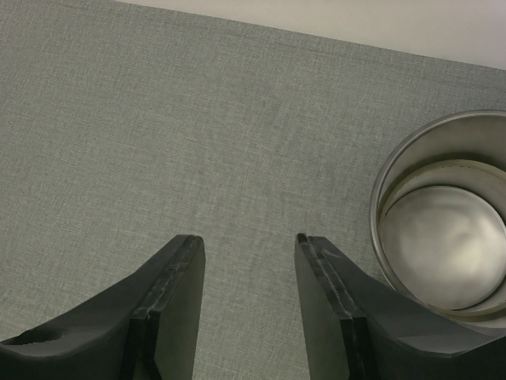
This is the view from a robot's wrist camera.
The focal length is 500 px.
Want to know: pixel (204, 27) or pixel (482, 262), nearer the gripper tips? Pixel (482, 262).
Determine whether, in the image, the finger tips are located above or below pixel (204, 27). Below.
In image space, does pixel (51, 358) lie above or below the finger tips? Below.
